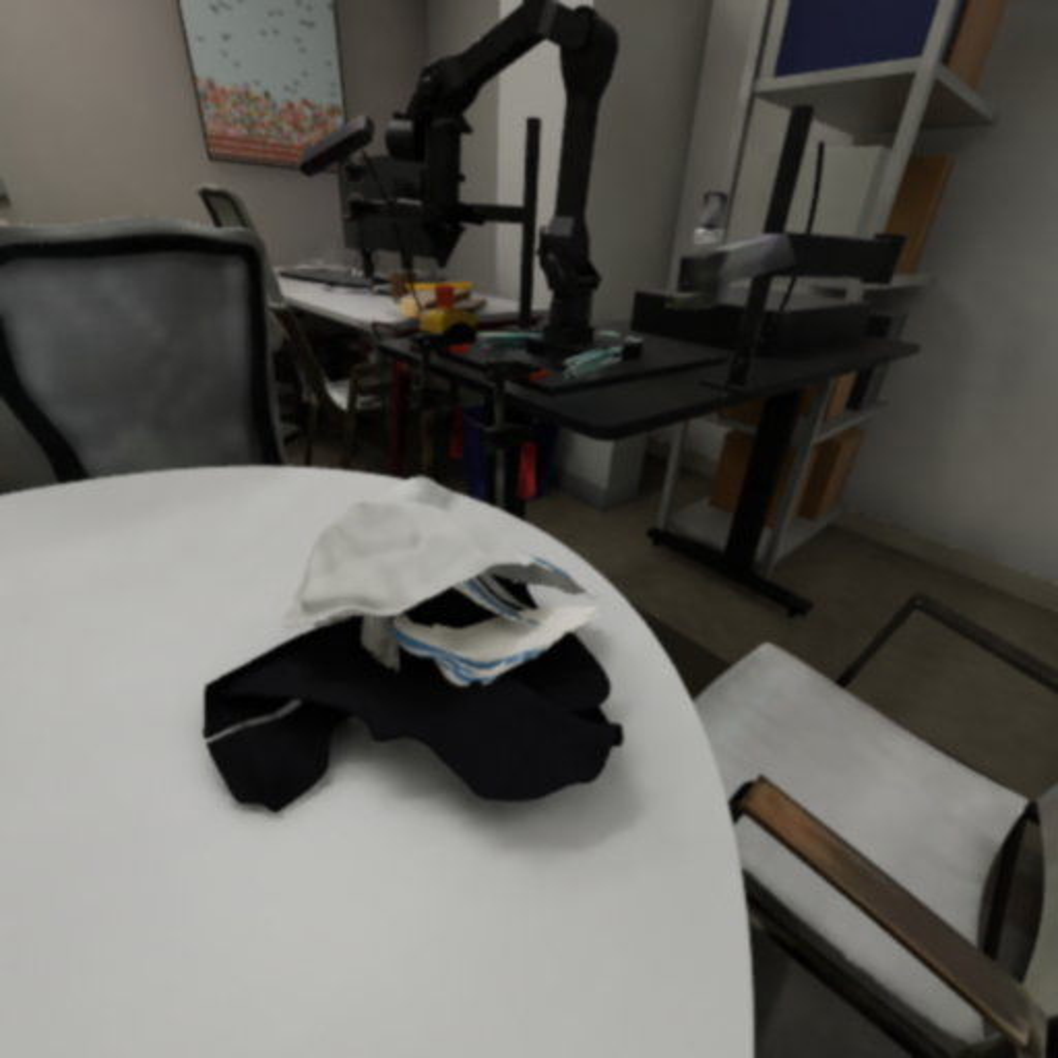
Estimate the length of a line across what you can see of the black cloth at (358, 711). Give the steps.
Physical size ≈ 26.2 cm
Opposite edges: (204, 718), (605, 701)
Size in pixels = sqrt((605 - 204)^2 + (718 - 701)^2) = 401 px
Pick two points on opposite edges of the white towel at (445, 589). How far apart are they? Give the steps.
Physical size ≈ 19.0 cm
Opposite edges: (318, 537), (561, 638)
Size in pixels = sqrt((561 - 318)^2 + (638 - 537)^2) = 263 px
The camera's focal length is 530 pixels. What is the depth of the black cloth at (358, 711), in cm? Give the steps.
Depth = focal length * physical size / size in pixels = 530 * 26.2 / 401 = 34.6 cm
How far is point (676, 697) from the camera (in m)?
0.409
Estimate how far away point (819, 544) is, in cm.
206.5
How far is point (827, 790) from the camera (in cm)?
69.0
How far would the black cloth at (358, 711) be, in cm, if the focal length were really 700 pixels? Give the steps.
Depth = focal length * physical size / size in pixels = 700 * 26.2 / 401 = 45.7 cm
